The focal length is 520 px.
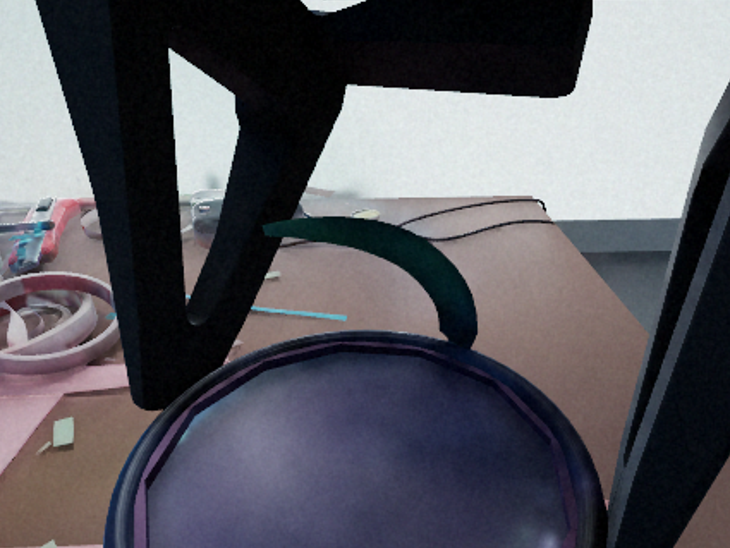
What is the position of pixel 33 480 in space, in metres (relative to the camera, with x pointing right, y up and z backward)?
(-0.153, -0.095, -0.242)

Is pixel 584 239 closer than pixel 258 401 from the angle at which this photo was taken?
No

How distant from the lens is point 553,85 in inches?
3.91

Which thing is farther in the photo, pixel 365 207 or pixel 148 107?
pixel 365 207

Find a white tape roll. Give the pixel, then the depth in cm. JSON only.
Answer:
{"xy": [76, 359], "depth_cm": 30.8}

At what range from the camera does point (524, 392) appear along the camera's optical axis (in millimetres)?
89

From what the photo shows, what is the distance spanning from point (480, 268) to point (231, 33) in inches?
13.99

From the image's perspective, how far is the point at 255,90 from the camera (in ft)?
0.326

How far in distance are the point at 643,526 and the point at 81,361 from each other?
0.326 m

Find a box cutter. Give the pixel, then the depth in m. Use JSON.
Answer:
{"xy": [33, 255], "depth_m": 0.432}

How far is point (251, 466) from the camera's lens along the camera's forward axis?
78 millimetres

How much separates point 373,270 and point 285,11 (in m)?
0.328

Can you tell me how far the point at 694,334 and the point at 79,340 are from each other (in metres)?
0.359

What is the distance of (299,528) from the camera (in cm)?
6.9

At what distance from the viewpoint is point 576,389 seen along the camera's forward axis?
0.288 m

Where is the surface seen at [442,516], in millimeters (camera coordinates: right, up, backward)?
(10, -33, -70)

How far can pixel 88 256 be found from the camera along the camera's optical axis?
0.459 m

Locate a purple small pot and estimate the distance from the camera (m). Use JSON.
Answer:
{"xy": [219, 392], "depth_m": 0.092}

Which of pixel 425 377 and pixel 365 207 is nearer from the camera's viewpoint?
pixel 425 377

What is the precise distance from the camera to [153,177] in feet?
0.254
